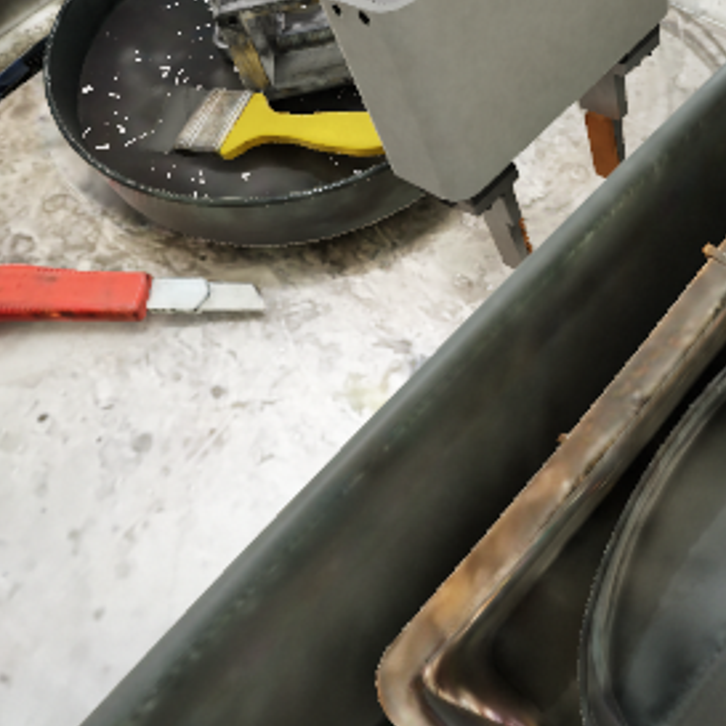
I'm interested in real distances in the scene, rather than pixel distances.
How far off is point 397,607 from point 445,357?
9.8cm

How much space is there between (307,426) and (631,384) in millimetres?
188

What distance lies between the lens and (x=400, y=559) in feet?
0.968

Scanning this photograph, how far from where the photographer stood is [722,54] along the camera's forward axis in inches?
18.72

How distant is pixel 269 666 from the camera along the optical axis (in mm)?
272

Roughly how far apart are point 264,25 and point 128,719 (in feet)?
1.242

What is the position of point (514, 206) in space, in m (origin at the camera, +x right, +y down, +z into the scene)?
(0.064, -0.066, 0.349)

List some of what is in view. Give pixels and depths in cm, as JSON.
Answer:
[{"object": "yellow paint brush", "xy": [235, 123], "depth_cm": 46.8}, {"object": "blue handled brush", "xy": [19, 67], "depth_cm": 99.1}]

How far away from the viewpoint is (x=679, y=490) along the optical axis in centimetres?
30.2

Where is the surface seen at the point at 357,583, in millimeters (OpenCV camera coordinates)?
(-1, 72, 284)

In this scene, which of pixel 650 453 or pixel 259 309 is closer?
pixel 650 453

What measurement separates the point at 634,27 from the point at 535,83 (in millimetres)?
60

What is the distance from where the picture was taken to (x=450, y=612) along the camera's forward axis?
0.918 ft

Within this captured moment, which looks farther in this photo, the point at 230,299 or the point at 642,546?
the point at 230,299

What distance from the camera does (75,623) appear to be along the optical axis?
394 millimetres

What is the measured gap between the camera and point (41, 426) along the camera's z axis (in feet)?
1.453

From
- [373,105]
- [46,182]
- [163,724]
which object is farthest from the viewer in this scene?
[46,182]

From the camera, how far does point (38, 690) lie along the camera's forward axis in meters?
0.384
